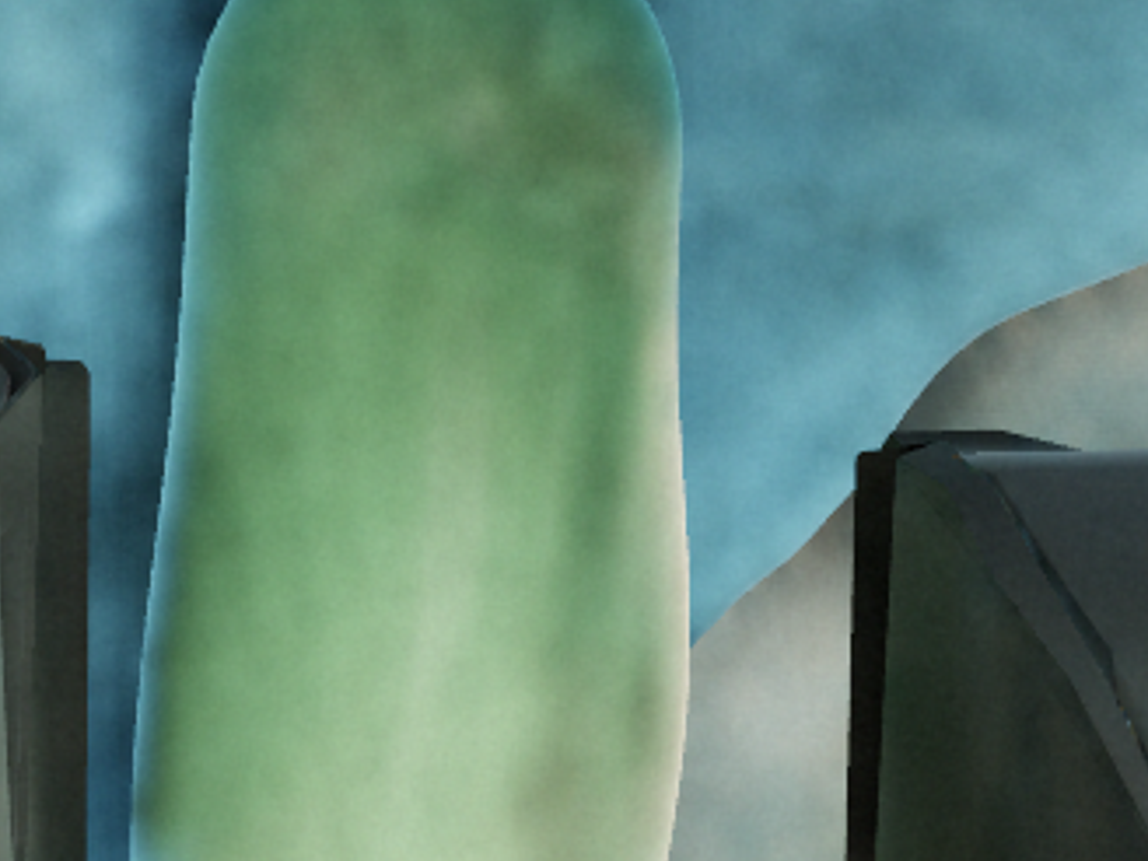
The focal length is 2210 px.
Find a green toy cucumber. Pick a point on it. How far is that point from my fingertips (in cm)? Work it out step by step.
Where the fingertips would meet: pixel (454, 562), depth ≈ 8.2 cm
Green toy cucumber: pixel (442, 442), depth ≈ 6.6 cm
Forward = object depth - fingertip depth = 6.6 - 8.2 = -1.6 cm
Right of the fingertips ≈ -0.1 cm
Down from the fingertips ≈ -0.7 cm
Total distance = sqrt(forward^2 + right^2 + down^2) = sqrt((-1.6)^2 + (-0.1)^2 + (-0.7)^2) = 1.7 cm
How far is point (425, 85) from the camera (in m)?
0.063
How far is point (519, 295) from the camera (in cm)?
6.4
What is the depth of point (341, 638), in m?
0.069
